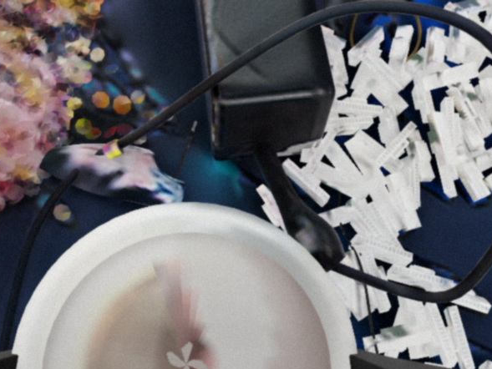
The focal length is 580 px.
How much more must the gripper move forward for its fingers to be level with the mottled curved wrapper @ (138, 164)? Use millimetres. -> 150 millimetres
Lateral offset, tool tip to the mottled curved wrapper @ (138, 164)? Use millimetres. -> left by 33 millimetres
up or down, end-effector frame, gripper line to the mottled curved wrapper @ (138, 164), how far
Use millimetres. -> up by 28 millimetres
